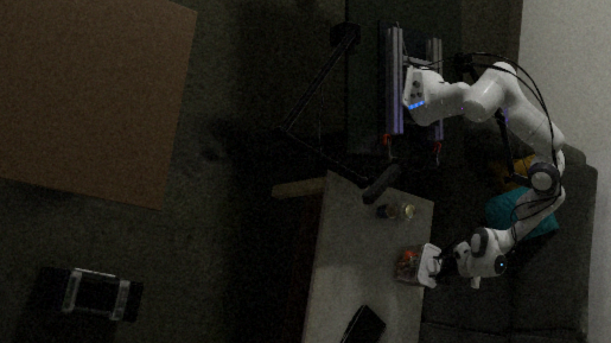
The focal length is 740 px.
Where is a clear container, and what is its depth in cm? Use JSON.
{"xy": [407, 270], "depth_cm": 292.1}
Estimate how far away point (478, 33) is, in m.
4.233
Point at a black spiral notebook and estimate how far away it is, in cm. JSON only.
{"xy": [357, 336], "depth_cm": 279.8}
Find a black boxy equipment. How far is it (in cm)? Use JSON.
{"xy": [52, 298], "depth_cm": 238.7}
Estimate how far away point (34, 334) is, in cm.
248.6
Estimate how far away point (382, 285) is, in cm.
294.2
